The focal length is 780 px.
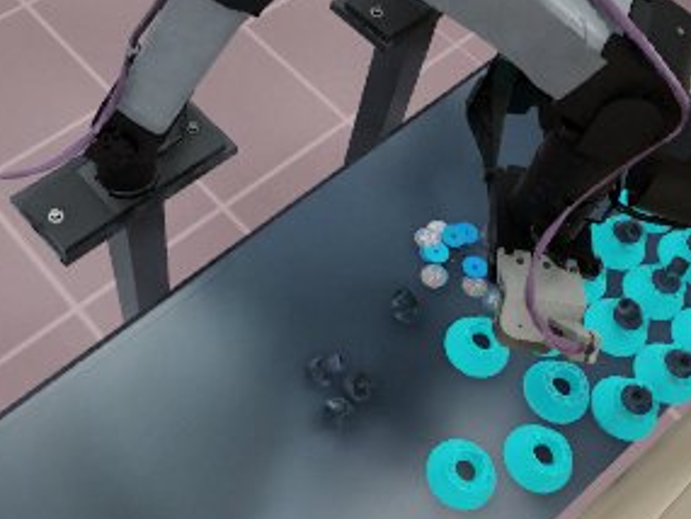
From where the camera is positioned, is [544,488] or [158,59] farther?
[544,488]

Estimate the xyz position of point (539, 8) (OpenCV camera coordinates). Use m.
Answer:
(0.106, -0.140, 0.453)

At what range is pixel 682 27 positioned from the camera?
0.49 m

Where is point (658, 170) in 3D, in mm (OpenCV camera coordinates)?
(200, -57, 536)

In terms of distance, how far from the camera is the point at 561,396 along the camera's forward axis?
75.7 cm

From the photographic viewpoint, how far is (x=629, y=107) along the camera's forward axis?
474 millimetres

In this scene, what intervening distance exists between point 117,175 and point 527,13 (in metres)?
0.44

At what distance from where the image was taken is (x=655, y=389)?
798mm

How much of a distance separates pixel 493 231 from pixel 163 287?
0.54 meters

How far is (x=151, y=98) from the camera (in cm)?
63.5

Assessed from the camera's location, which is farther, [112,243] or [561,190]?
[112,243]

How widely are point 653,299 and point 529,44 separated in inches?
17.56

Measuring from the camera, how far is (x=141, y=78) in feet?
2.04

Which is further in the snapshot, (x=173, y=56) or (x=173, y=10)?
(x=173, y=56)

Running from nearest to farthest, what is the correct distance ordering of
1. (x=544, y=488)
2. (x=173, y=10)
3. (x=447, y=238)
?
(x=173, y=10) < (x=544, y=488) < (x=447, y=238)

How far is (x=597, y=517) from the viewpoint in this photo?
68.8 centimetres

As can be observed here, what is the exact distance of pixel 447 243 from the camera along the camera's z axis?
2.746ft

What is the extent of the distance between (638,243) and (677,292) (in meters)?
0.06

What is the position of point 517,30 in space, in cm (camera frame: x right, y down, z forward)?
(9.8, -13.2, 46.8)

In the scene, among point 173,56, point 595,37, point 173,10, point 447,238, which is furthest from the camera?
point 447,238

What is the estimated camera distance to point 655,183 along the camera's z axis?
538 mm

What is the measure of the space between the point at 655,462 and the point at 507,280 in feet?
0.84

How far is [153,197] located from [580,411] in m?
0.47
